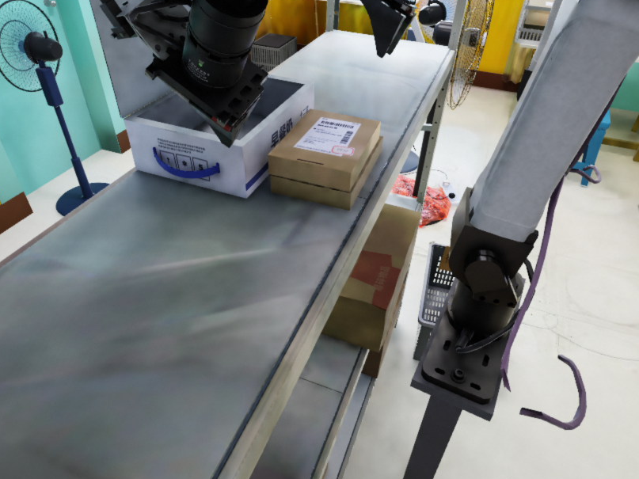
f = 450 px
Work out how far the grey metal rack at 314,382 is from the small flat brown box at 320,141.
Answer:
61.4 centimetres
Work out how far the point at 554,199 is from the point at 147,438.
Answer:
41.1 centimetres
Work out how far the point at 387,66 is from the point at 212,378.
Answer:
98.5 centimetres
